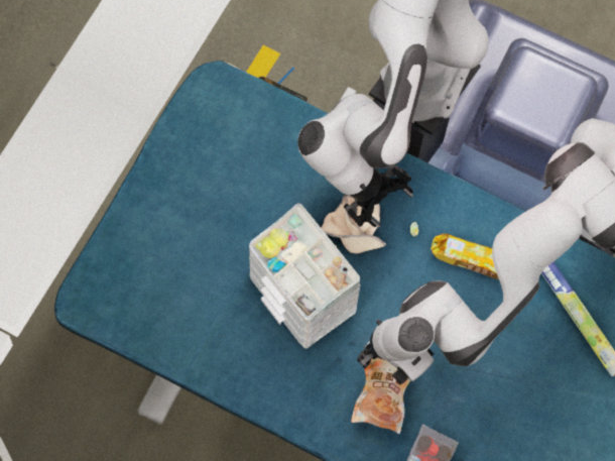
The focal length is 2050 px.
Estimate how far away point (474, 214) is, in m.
4.542
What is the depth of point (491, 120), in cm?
460.6
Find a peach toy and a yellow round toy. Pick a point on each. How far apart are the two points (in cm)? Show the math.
Peach toy: at (336, 273), depth ≈ 422.0 cm
Yellow round toy: at (276, 241), depth ≈ 422.5 cm
Gap in the image plane ≈ 13.9 cm
Depth gap = 422.5 − 422.0 = 0.5 cm
Straight-line distance = √(gap in the image plane² + depth gap²) = √(13.9² + 0.5²) = 13.9 cm
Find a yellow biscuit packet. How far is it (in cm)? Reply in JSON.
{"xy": [469, 253], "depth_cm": 446.5}
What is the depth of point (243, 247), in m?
4.479
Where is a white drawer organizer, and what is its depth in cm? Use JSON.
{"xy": [308, 334], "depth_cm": 430.7}
